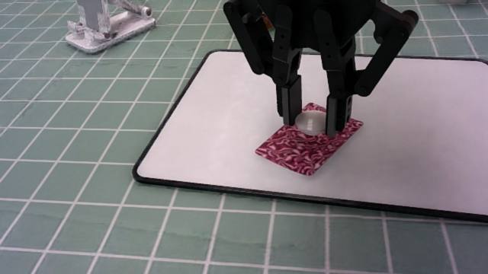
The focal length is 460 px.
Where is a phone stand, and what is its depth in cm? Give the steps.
Position in the image: (120, 27)
Edge pixels: (68, 27), (153, 27)
Size in pixels = 153 - 68 = 85 px
Actual size ≈ 10.5 cm
Distance from the camera = focal length · actual size / size in pixels = 460 · 10.5 / 85 = 56.8 cm
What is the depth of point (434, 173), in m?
0.344
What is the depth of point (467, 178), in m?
0.337
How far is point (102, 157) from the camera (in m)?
0.399
